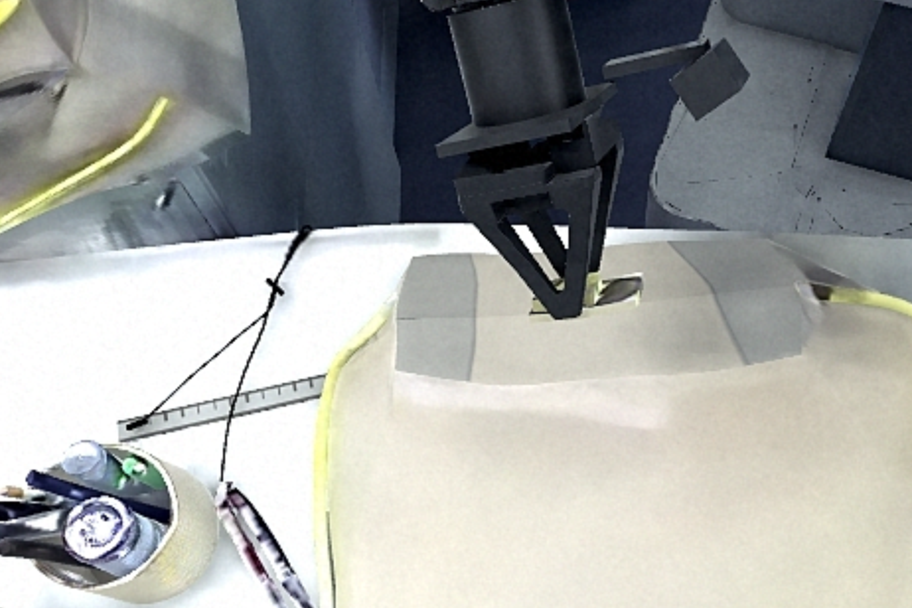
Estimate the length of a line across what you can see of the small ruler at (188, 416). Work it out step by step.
Physical size ~ 7.8 cm
Edge pixels: (118, 432), (230, 407)
Apparent size = sqrt((230 - 118)**2 + (432 - 407)**2) = 115 px
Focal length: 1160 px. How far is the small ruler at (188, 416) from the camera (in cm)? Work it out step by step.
Distance from the camera = focal length * physical size / apparent size = 1160 * 7.8 / 115 = 78.7 cm
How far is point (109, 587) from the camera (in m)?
0.67
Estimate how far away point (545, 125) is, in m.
0.52
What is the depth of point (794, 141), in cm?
137.4
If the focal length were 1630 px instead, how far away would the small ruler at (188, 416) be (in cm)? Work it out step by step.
Distance from the camera = focal length * physical size / apparent size = 1630 * 7.8 / 115 = 110.6 cm
